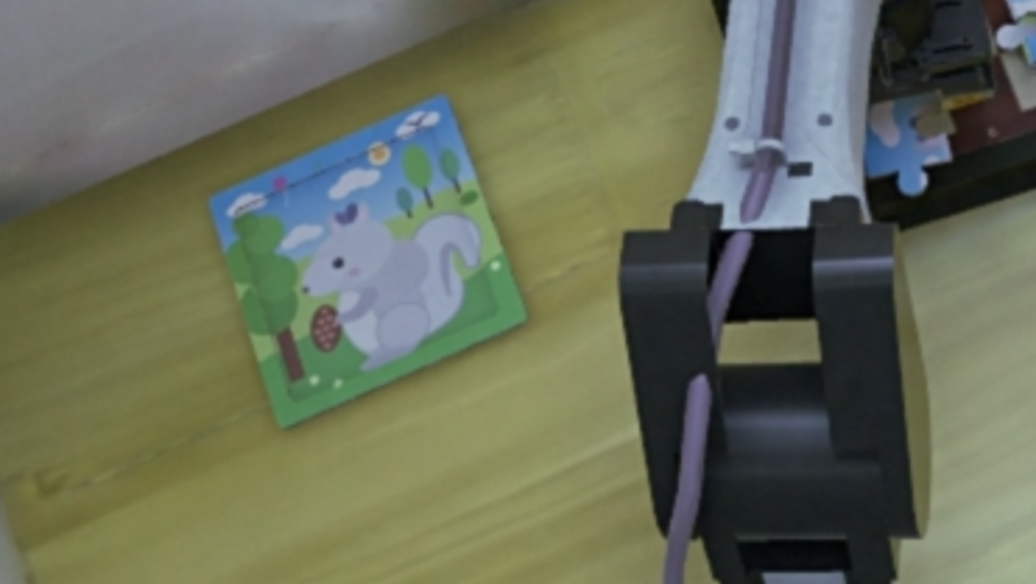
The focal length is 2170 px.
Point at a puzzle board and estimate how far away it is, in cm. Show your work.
Position in the image: (356, 230)
Endpoints: (244, 315), (488, 207)
Span in the image = sqrt((488 - 244)^2 + (315 - 207)^2) = 267 px
True span: about 14.9 cm
Depth = focal length * true span / span in the image = 2170 * 14.9 / 267 = 121.1 cm
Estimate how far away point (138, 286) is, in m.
1.238
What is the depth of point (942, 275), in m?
1.161
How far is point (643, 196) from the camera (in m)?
1.206
